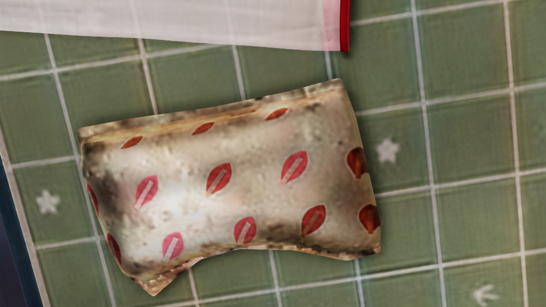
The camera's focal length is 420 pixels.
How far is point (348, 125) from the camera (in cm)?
22.4
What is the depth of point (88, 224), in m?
0.251
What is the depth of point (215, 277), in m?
0.258
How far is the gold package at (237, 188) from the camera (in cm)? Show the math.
Real size ≈ 15.0 cm
Edge pixels: (97, 216), (366, 164)
Size in the image = √((366 − 97)² + (216 − 164)²) = 274 px
Depth = focal length × real size / size in the image = 420 × 15.0 / 274 = 23.0 cm
